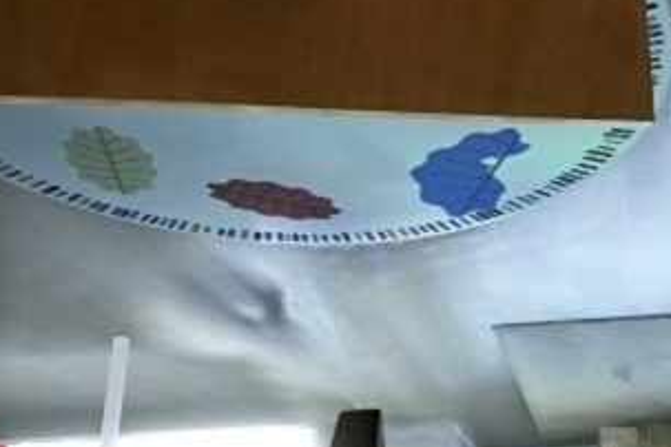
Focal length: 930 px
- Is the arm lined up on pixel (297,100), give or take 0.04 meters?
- no
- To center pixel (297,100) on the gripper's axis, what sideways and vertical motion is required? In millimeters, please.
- Move the gripper 96 millimeters left and 33 millimeters up.
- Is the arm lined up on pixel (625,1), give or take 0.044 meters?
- no
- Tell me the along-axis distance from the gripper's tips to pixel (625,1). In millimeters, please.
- 307 millimeters forward.
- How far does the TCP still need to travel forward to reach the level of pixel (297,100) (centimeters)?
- 26.4 centimeters or so.
